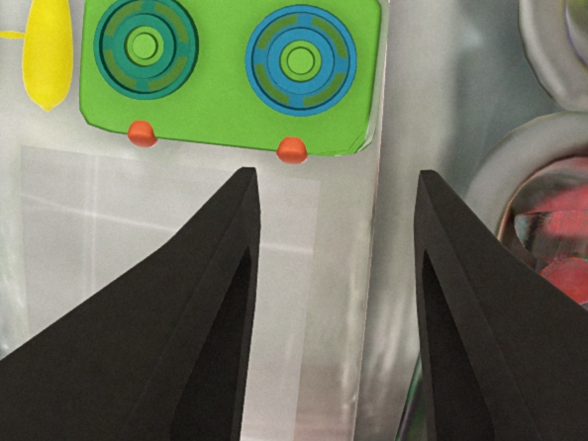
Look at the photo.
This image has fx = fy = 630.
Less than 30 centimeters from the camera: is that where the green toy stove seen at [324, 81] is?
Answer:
yes
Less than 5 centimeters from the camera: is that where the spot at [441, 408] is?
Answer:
no
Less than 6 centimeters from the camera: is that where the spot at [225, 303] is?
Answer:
no
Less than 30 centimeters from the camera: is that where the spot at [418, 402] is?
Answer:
yes
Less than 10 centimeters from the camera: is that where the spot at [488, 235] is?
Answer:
yes
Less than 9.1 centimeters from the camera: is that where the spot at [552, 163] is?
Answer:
no
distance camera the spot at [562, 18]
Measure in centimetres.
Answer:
14
